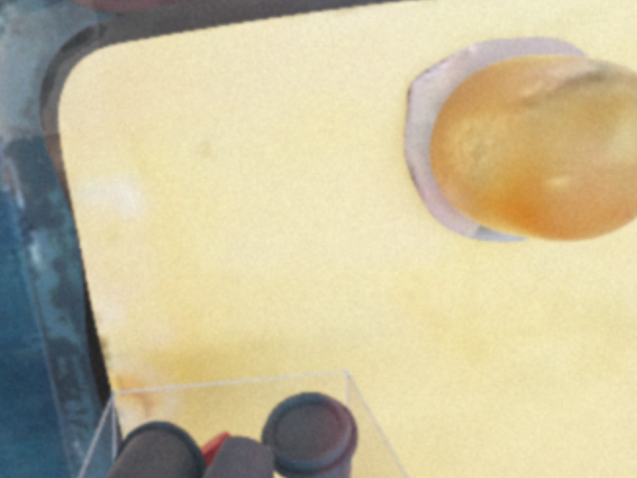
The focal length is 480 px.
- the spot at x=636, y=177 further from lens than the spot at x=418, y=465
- nope
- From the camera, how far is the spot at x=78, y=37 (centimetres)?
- 16.7 centimeters
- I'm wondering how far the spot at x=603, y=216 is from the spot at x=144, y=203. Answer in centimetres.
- 16.8 centimeters
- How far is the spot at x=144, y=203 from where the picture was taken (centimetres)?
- 19.3 centimeters
